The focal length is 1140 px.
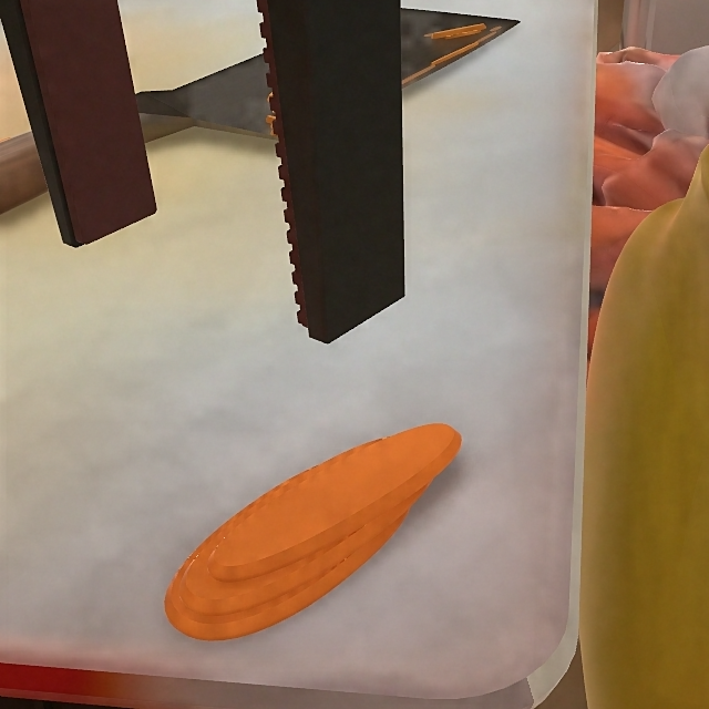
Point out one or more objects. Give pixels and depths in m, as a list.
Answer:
- carrot slice [346, 490]: 0.243 m

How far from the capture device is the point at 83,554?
0.246m

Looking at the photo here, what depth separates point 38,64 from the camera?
23.4 cm

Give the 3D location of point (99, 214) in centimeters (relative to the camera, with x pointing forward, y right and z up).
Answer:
(25.4, -5.7, 3.1)

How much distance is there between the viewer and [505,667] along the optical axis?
0.209 meters

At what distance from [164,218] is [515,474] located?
0.193 m

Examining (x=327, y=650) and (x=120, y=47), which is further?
(x=120, y=47)

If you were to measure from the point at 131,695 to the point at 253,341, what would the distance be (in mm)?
124

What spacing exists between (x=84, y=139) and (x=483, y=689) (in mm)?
140

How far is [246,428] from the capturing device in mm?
283

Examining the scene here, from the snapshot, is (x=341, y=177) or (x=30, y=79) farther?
(x=30, y=79)

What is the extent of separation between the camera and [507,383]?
0.951 ft

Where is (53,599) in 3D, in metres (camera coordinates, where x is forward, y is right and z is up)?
(0.234, -0.062, -0.050)

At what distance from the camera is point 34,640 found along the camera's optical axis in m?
0.224

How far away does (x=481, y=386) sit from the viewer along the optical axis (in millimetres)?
290

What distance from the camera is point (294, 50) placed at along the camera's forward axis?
0.590ft

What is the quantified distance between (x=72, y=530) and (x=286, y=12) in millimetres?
131
